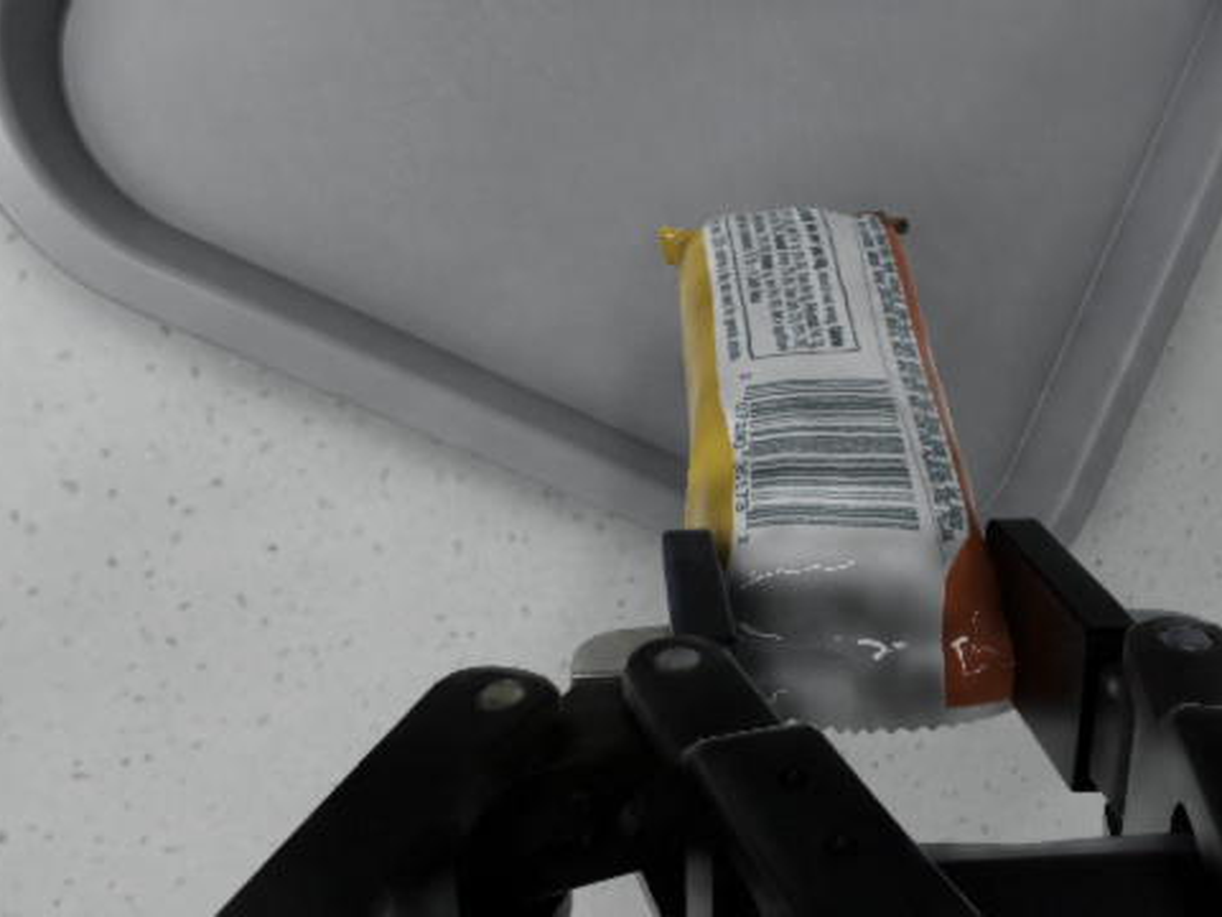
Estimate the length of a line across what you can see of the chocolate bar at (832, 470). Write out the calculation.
Actual size: about 4.2 cm
Edges: (685, 508), (954, 440)
Size in pixels = sqrt((954 - 685)^2 + (508 - 440)^2) = 277 px
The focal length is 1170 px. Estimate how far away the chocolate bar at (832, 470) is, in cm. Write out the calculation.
Depth = focal length * actual size / size in pixels = 1170 * 4.2 / 277 = 17.7 cm
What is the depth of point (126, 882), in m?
0.278
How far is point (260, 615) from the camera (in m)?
0.280
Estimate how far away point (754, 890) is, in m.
0.087
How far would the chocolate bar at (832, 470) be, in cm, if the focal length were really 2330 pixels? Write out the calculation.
Depth = focal length * actual size / size in pixels = 2330 * 4.2 / 277 = 35.3 cm
